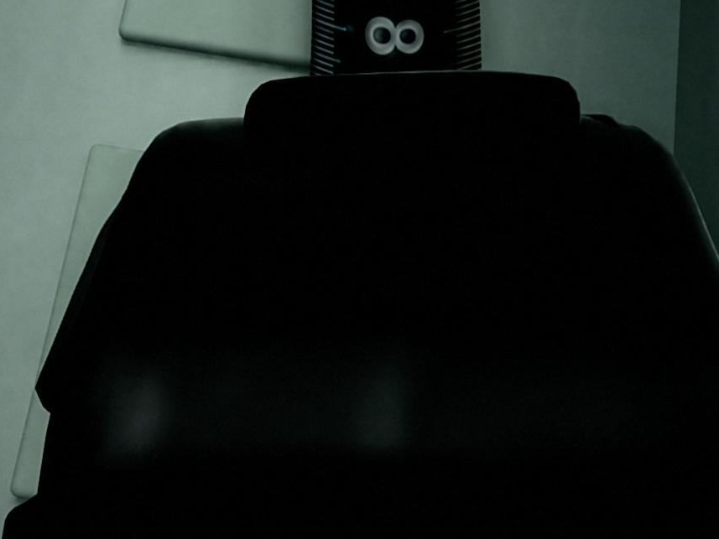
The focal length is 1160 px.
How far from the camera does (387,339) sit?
2.43 inches

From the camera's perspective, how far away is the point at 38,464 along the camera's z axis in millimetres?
143

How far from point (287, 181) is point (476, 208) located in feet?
0.037

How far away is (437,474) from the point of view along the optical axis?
56 millimetres

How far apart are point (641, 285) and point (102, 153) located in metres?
0.108

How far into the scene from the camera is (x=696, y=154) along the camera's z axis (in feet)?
0.512

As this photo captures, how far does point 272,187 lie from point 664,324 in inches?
0.92

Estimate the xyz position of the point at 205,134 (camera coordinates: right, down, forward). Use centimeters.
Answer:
(-1.0, -0.9, 7.5)

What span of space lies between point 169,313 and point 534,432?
20mm

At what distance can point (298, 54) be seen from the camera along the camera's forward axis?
163 mm

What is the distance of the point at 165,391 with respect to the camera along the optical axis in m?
0.060

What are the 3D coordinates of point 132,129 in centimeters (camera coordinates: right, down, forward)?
(-3.2, -2.0, 16.1)

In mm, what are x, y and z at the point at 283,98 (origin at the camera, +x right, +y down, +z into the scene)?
(-5, -11, 75)

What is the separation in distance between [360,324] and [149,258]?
0.012 metres

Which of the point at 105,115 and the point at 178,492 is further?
the point at 105,115

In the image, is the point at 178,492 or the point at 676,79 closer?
the point at 178,492

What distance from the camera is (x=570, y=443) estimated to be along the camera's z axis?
0.192ft

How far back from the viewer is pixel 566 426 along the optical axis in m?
0.059

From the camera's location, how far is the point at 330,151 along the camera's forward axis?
0.233 feet

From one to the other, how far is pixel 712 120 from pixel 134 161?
77 mm

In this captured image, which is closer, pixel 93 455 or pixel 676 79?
pixel 93 455
